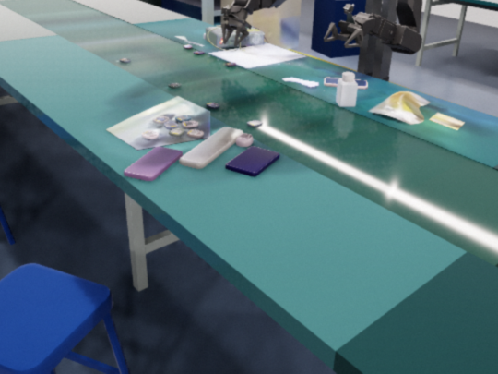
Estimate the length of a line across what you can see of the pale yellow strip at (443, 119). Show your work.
Physical size ≈ 9.9 cm
Endpoints: (433, 116), (461, 126)
Size in pixels = √((461 − 433)² + (126 − 116)²) = 30 px
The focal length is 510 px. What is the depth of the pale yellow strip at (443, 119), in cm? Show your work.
Depth = focal length × physical size ÷ size in pixels = 510 × 9.9 ÷ 30 = 168.3 cm
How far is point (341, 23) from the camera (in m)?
1.923
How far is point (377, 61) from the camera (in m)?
2.408
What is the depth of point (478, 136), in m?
1.503
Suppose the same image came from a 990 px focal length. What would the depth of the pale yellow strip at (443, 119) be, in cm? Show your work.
Depth = focal length × physical size ÷ size in pixels = 990 × 9.9 ÷ 30 = 326.7 cm
